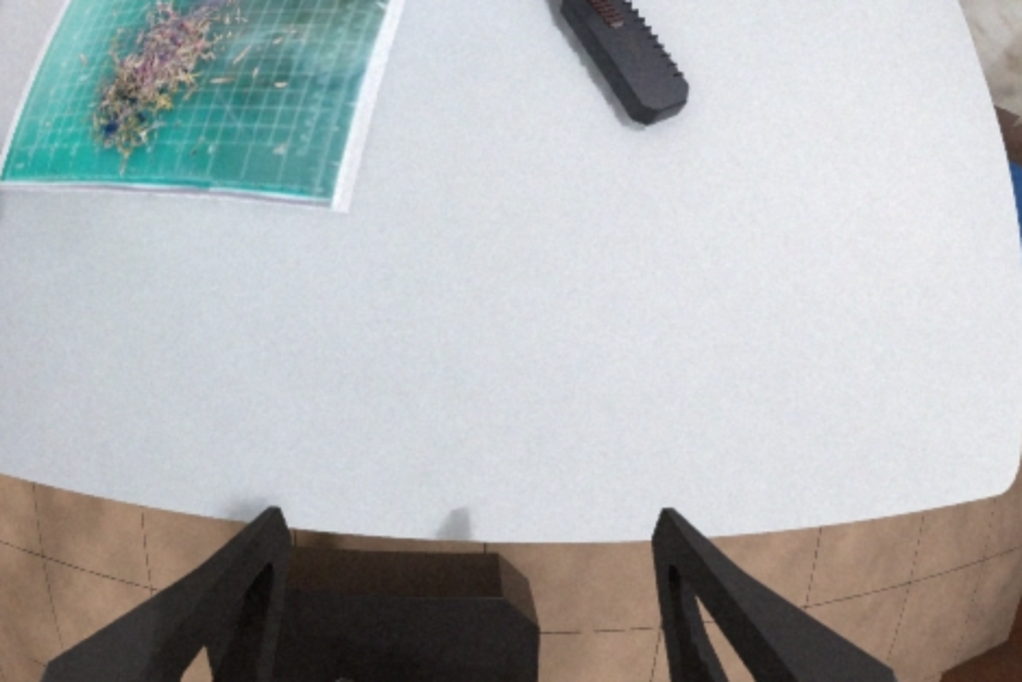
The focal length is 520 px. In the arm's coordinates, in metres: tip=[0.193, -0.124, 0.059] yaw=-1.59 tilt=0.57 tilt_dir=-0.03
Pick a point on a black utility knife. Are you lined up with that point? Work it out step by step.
Black utility knife: at (633, 83)
Spot straight below the gripper: (473, 444)
Offset right in the picture ≈ 0.088 m
Offset up in the picture ≈ 0.196 m
Picture right, in the arm's axes = (cos(yaw), sin(yaw)) = (cos(-1.59), sin(-1.59)) = (-0.019, -1.000)
Picture up, in the arm's axes = (-sin(yaw), cos(yaw)) = (1.000, -0.019)
Move = offset right × picture right + offset up × picture up = 0.088 × (-0.019, -1.000) + 0.196 × (1.000, -0.019) = (0.194, -0.092) m
New position = tip + move = (0.193, -0.124) + (0.194, -0.092) = (0.387, -0.216) m
Distance to move = √(0.194² + (-0.092)²) = 0.215 m
Lined up (within 0.02 m)? 0.215 ≥ 0.02, so no
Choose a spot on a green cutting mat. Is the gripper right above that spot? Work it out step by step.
Green cutting mat: at (345, 3)
Spot straight below the gripper: (473, 444)
Offset right in the picture ≈ -0.080 m
Offset up in the picture ≈ 0.271 m
Picture right, in the arm's axes = (cos(yaw), sin(yaw)) = (cos(-1.59), sin(-1.59)) = (-0.019, -1.000)
Picture up, in the arm's axes = (-sin(yaw), cos(yaw)) = (1.000, -0.019)
Move = offset right × picture right + offset up × picture up = -0.080 × (-0.019, -1.000) + 0.271 × (1.000, -0.019) = (0.273, 0.075) m
New position = tip + move = (0.193, -0.124) + (0.273, 0.075) = (0.466, -0.049) m
Distance to move = √(0.273² + 0.075²) = 0.283 m
Lined up (within 0.02 m)? 0.283 ≥ 0.02, so no
